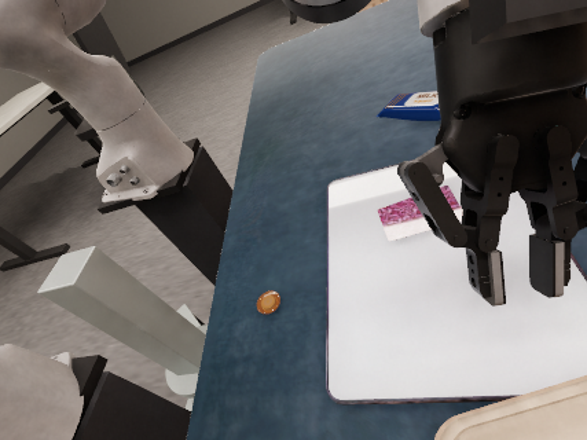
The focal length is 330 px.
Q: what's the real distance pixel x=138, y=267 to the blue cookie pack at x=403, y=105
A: 1.656 m
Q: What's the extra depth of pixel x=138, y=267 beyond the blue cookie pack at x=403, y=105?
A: 1.240 m
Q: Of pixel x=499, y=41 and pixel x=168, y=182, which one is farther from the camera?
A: Pixel x=168, y=182
